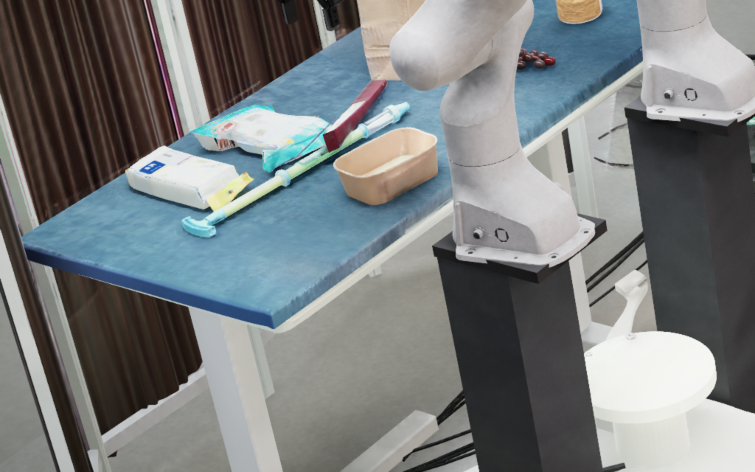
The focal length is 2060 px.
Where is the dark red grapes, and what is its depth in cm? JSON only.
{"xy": [533, 54], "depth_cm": 368.4}
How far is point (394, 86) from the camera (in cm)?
371.3
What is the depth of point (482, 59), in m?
2.95
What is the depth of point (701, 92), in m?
3.33
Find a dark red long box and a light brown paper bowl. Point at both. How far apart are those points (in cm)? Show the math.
Dark red long box: at (363, 102), depth ≈ 359.6 cm
Light brown paper bowl: at (396, 153), depth ≈ 342.7 cm
Offset across the image ≈ 10.9 cm
Depth offset = 359.6 − 342.7 = 16.9 cm
Straight-line distance = √(offset across the image² + depth offset²) = √(10.9² + 16.9²) = 20.1 cm
